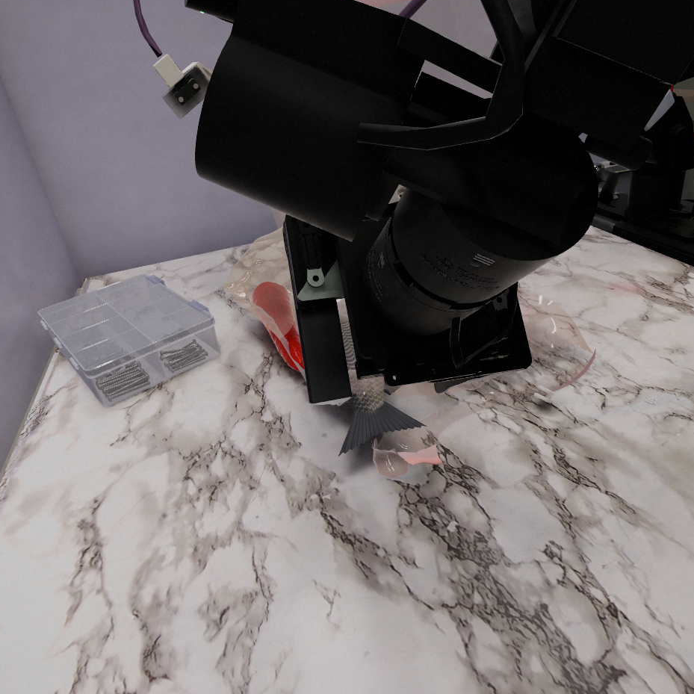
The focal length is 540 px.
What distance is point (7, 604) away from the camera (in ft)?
1.080

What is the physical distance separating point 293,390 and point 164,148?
52.2cm

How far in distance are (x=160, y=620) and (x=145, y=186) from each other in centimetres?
69.2

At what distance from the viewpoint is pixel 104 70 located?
74.3 cm

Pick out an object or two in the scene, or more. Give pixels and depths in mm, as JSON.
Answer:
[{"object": "clear plastic bag", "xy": [411, 447], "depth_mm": 389}, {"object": "clear plastic case", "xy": [149, 326], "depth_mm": 541}]

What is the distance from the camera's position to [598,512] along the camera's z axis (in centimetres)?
33.5

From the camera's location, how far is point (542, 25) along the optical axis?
13.7 cm

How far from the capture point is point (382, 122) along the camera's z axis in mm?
161

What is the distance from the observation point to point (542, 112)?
0.140m

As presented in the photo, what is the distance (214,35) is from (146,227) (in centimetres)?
30.2

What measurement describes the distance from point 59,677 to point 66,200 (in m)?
0.707

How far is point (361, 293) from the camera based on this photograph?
26.6 centimetres

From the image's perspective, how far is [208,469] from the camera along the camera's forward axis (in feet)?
1.354

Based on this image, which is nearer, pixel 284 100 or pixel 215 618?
pixel 284 100

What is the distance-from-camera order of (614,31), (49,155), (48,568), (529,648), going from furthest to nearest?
(49,155) > (48,568) > (529,648) > (614,31)

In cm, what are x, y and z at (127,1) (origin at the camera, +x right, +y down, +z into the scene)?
(-29.7, -46.7, 71.4)

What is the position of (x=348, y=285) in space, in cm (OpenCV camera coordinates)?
(0.1, -3.0, 26.5)

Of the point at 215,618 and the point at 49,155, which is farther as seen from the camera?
the point at 49,155
